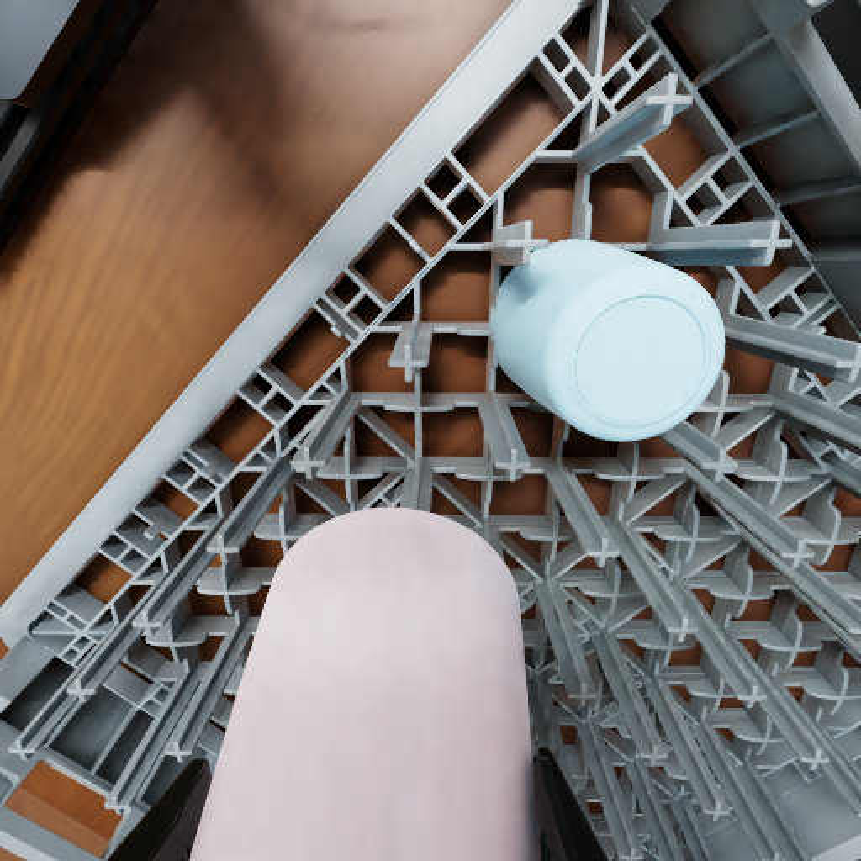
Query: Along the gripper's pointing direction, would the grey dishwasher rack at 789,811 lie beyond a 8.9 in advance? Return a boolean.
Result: False
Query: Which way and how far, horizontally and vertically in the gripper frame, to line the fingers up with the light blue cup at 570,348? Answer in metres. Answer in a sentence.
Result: To center the light blue cup at 570,348 on the tool axis, the gripper moves 0.055 m right and 0.071 m up.
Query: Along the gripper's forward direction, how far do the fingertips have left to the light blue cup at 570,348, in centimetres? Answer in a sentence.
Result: Moving straight along its axis, the tool tip reaches the level of the light blue cup at 570,348 after 8.2 cm.
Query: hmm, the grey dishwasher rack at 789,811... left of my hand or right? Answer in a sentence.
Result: Relative to the gripper, the grey dishwasher rack at 789,811 is on the right.
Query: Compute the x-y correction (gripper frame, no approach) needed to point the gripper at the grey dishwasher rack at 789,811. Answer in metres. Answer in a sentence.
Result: The alignment correction needed for the grey dishwasher rack at 789,811 in the gripper's frame is 0.260 m right and 0.266 m down.
